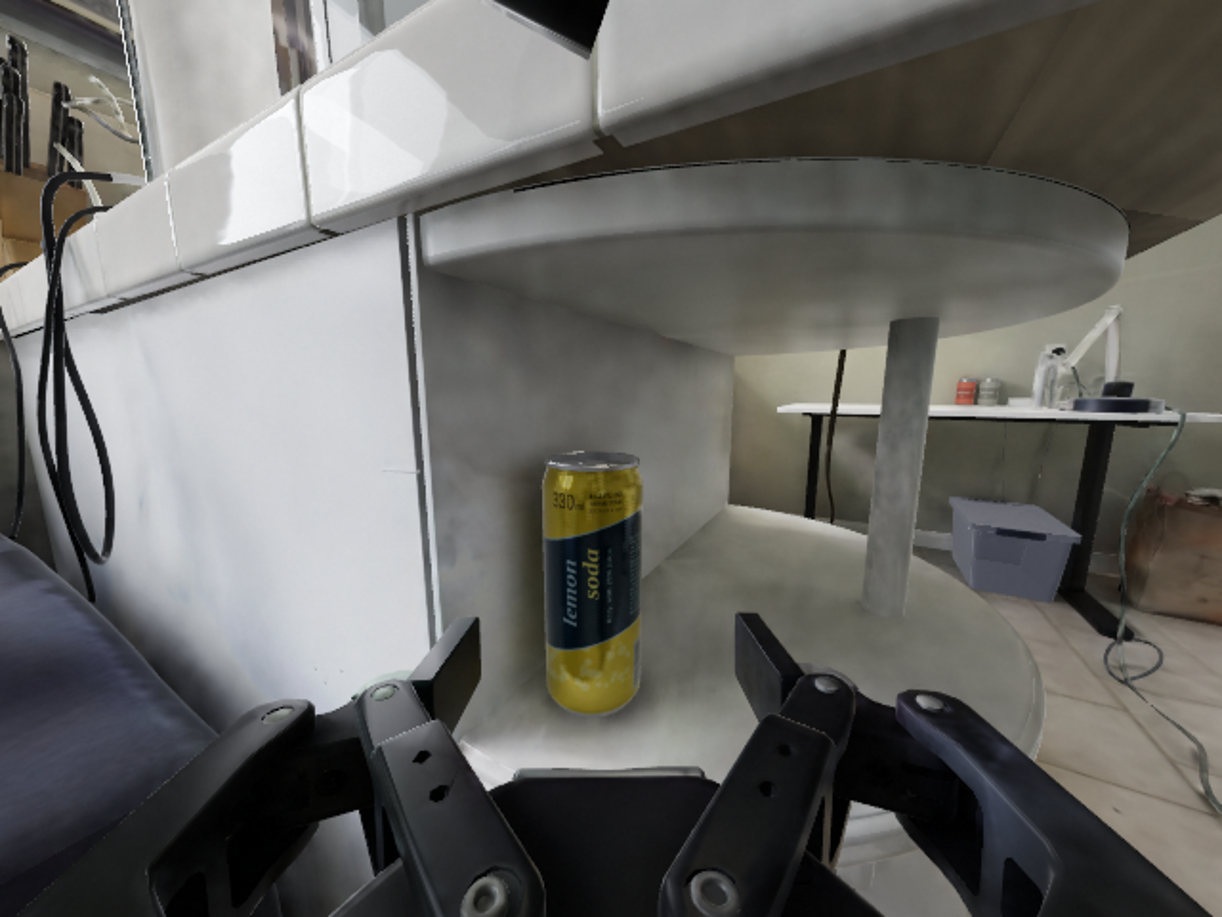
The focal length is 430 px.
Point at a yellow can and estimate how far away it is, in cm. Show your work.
Position in the image: (608, 572)
Edge pixels: (592, 450), (592, 717)
Size in pixels = 717 − 450 = 267 px
True size ≈ 15.0 cm
Distance from the camera = focal length × true size / size in pixels = 430 × 15.0 / 267 = 24.2 cm
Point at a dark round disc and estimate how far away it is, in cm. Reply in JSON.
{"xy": [1123, 404], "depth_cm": 126.7}
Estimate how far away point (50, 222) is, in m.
0.374
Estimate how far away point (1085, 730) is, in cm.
100.4
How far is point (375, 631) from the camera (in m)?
0.243
